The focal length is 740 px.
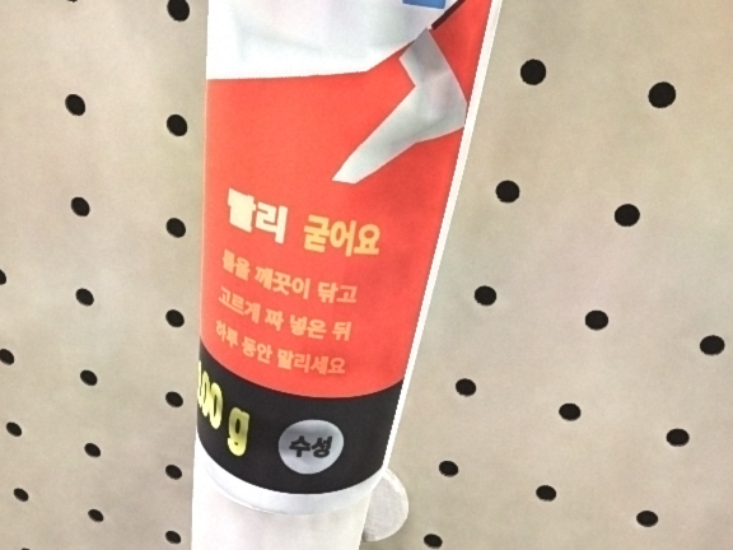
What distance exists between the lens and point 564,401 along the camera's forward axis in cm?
20.0

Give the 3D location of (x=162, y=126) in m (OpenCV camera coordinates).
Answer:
(-0.053, -0.039, 0.197)

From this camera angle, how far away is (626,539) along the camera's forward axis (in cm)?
21.4

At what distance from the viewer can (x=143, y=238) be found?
21.3 centimetres

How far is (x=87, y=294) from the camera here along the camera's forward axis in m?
0.285

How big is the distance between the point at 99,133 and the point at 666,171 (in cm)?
14.5

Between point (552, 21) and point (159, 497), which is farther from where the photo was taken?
point (159, 497)

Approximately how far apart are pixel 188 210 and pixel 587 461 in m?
0.131

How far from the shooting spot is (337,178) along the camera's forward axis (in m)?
0.096

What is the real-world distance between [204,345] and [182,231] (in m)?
0.154

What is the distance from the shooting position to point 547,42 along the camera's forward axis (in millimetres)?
165

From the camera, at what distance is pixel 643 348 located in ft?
0.619

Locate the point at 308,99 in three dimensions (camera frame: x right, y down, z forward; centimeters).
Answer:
(-0.7, -2.2, 9.3)

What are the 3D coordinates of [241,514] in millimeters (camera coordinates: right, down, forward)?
(-20, 39, 121)

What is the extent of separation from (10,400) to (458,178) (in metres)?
0.205

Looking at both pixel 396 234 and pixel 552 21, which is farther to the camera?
pixel 552 21

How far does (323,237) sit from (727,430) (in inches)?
5.70

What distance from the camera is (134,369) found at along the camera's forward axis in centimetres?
23.3

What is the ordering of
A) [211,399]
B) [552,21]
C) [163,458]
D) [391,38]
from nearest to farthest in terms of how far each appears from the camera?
[391,38], [211,399], [552,21], [163,458]

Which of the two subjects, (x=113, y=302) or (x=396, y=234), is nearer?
(x=396, y=234)

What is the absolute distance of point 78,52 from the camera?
0.639 feet

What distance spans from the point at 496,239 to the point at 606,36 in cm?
5.4

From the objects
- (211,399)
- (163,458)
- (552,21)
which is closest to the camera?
(211,399)
